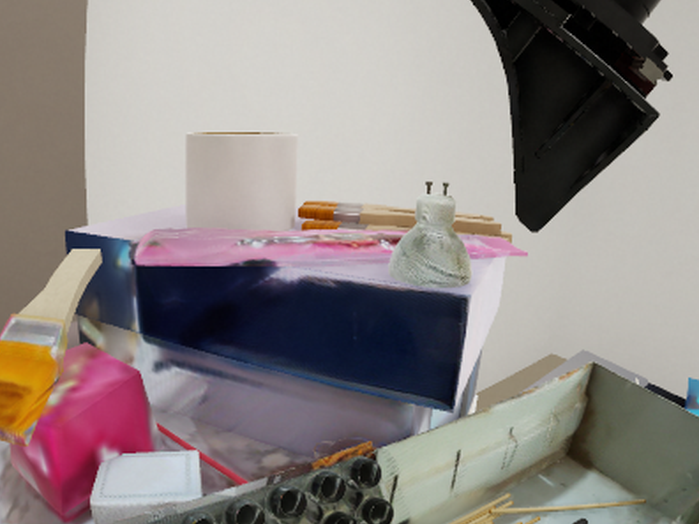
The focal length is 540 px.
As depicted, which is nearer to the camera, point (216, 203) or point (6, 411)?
point (6, 411)

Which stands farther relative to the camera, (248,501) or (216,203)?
(216,203)

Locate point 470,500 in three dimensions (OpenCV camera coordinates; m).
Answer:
(0.084, 0.161, 0.340)

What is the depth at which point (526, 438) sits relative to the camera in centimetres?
36.1

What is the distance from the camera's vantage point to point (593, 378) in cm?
39.1

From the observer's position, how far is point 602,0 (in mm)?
182

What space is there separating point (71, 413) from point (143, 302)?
0.392ft

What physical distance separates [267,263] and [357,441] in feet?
0.39

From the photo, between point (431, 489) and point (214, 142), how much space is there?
27.1 centimetres

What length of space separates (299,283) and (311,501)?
121 mm

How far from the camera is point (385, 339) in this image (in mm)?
293

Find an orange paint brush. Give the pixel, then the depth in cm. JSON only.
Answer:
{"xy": [11, 376], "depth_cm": 23.6}

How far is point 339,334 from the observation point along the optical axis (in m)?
0.30

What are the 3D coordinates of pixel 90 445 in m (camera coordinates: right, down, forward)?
(-0.137, 0.098, 0.255)

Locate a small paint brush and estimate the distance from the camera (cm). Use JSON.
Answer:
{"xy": [315, 212], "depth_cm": 40.0}

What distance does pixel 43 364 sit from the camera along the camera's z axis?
0.805 feet

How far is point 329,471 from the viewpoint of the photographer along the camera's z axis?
0.808ft

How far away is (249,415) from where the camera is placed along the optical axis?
348mm

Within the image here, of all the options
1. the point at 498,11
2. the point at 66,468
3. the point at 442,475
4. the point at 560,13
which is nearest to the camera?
the point at 560,13

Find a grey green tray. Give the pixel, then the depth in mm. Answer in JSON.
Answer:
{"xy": [579, 413], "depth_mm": 400}
